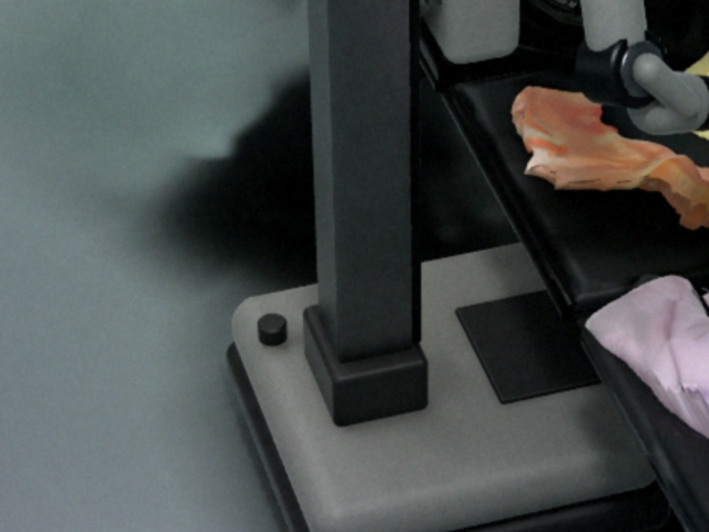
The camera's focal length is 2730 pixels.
[INFO] estimated depth of the large lilac towel at column 697, row 388: 3.13 metres
[INFO] nearer of the spot at pixel column 94, row 335 and the spot at pixel column 365, row 255: the spot at pixel column 365, row 255
[INFO] depth to the orange towel at column 573, row 159: 3.53 metres
[INFO] the spot at pixel column 5, row 308 depth (from camera): 4.04 metres
